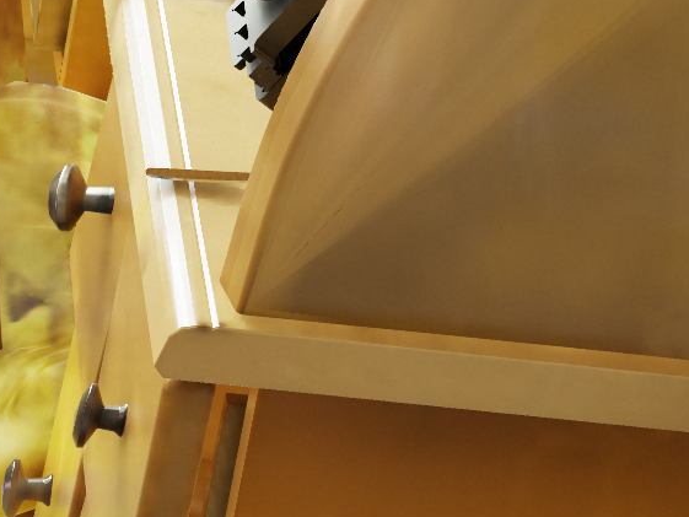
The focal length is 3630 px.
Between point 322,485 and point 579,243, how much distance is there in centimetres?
14.2

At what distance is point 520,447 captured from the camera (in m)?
1.41

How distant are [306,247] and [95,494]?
23.8 centimetres

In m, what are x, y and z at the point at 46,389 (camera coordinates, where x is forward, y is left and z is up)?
(1.856, 0.153, -0.067)

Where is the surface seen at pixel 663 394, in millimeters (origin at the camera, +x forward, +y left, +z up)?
(1381, -121, -52)

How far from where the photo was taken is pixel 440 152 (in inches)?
52.41

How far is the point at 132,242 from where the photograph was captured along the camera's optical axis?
4.966ft

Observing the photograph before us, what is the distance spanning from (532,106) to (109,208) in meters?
0.36

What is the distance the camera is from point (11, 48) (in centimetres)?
217.0

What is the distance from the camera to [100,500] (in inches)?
59.93

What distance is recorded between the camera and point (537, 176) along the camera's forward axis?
1.34 meters

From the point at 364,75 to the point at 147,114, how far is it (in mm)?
199

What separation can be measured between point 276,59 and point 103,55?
2.934 ft

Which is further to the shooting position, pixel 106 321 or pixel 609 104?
pixel 106 321

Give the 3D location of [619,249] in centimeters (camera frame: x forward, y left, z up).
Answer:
(136.2, -10.3, 0.3)

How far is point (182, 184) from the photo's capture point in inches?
56.62

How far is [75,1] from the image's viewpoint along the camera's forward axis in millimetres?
2246

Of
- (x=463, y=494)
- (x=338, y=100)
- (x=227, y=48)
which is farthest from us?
(x=227, y=48)

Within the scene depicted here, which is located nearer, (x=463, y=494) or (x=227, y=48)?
(x=463, y=494)

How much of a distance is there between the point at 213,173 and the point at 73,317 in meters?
0.51

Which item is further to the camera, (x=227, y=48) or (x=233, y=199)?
(x=227, y=48)

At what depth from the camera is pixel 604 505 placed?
1425 millimetres

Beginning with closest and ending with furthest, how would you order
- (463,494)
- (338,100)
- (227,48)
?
(338,100) < (463,494) < (227,48)
